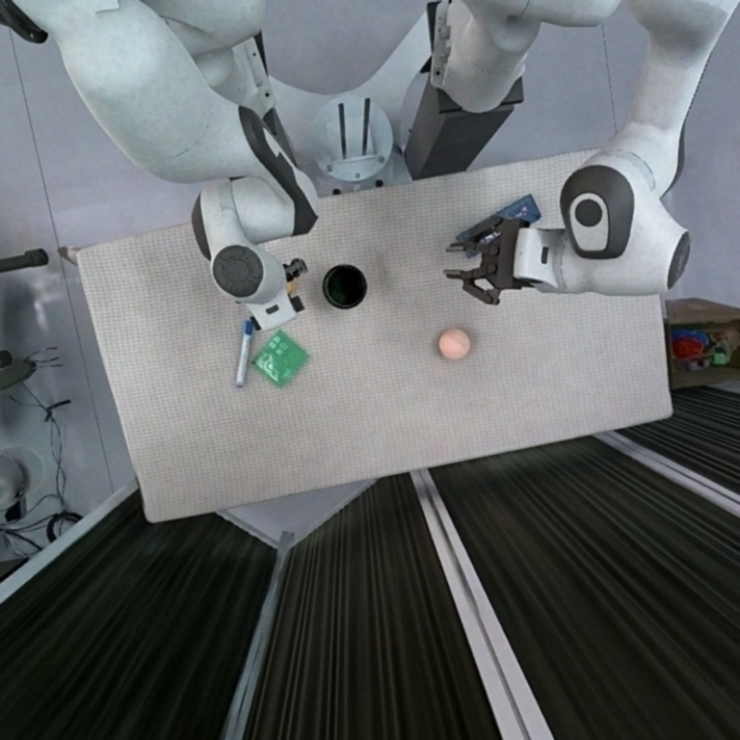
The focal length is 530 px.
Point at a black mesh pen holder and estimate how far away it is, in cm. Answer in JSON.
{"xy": [340, 282], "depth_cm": 110.6}
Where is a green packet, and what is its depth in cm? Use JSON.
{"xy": [277, 355], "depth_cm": 111.4}
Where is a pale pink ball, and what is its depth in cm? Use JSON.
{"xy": [451, 348], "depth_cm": 107.2}
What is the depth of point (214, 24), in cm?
68.3
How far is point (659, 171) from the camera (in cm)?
61.6
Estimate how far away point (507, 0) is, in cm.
72.2
